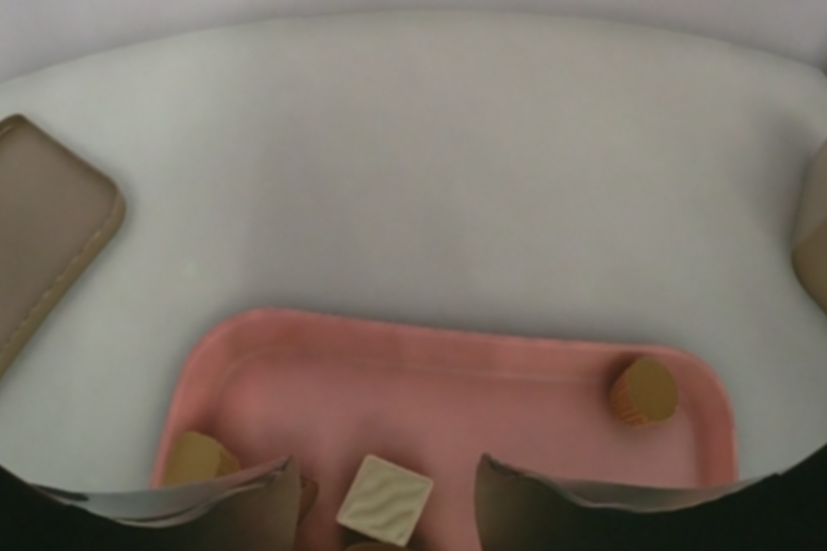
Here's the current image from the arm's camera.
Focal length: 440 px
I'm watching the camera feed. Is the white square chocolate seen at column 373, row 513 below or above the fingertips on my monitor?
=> below
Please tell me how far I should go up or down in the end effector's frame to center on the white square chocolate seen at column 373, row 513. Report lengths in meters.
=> 0.04 down
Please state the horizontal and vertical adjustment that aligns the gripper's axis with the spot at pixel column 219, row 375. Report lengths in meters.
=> 0.07 to the left, 0.02 down
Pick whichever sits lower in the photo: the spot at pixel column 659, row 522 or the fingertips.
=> the spot at pixel column 659, row 522
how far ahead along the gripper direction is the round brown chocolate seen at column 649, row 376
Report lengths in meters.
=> 0.04
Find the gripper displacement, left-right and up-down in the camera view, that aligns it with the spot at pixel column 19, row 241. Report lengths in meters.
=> 0.21 to the left, 0.01 up
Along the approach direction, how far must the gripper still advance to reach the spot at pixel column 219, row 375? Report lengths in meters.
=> 0.05
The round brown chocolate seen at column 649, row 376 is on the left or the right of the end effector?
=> right
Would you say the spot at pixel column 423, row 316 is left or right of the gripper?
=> right
